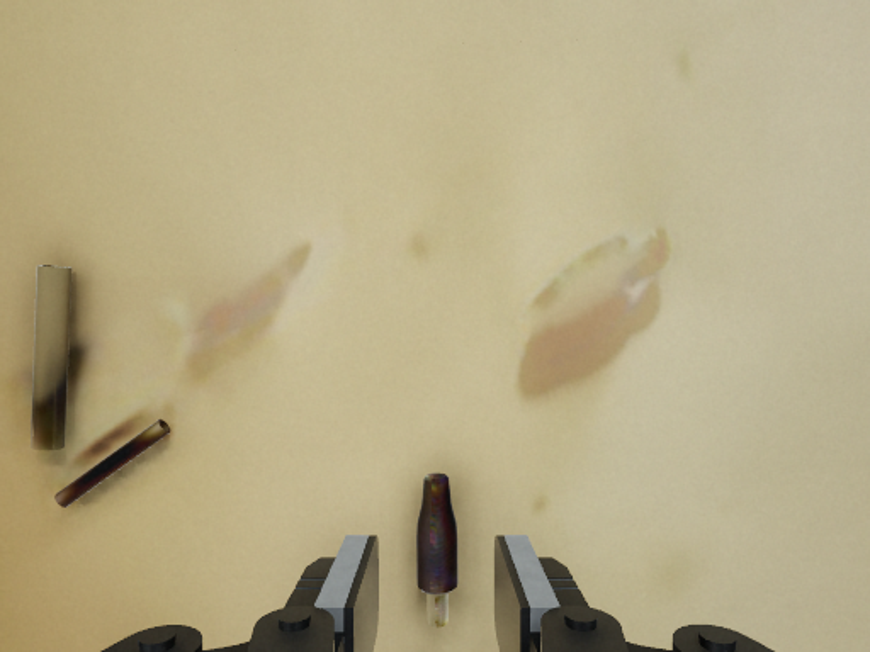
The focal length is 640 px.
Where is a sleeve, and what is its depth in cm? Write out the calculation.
Pixel: (53, 377)
Endpoints: (47, 449), (54, 265)
Span in pixels = sqrt((54 - 47)^2 + (449 - 265)^2) = 184 px
Real span: about 4.3 cm
Depth = focal length * real span / span in pixels = 640 * 4.3 / 184 = 15.0 cm
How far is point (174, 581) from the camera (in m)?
0.160
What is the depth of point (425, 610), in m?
0.168
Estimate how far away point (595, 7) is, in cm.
15.5
